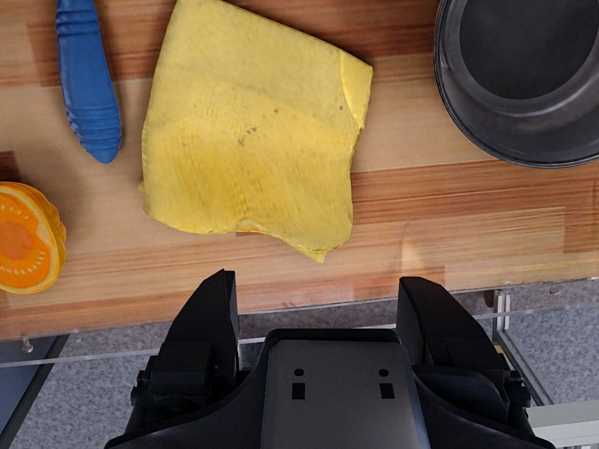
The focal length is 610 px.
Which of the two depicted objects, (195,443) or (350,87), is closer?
(195,443)

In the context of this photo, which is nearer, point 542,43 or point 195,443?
point 195,443

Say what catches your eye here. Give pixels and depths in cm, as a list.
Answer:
- orange toy food [12, 225]: 30.0 cm
- yellow napkin [269, 148]: 31.5 cm
- fork [82, 68]: 28.8 cm

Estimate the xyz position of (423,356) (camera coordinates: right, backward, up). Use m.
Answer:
(0.033, -0.161, -0.035)

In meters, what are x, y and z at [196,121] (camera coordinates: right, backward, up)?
(-0.052, -0.308, 0.052)

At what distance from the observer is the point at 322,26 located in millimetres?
303

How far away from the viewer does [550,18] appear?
0.30m

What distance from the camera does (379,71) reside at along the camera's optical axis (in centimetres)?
31.2

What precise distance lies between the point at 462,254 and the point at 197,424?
0.25m

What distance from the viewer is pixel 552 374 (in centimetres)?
113.2

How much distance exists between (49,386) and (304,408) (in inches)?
43.51

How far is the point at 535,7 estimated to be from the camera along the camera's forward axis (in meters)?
0.30

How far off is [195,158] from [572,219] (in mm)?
214

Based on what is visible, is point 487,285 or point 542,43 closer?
point 542,43

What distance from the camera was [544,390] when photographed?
853mm

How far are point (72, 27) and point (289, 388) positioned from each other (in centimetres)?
23.4

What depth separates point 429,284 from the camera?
189 mm

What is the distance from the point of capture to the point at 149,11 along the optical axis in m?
0.30
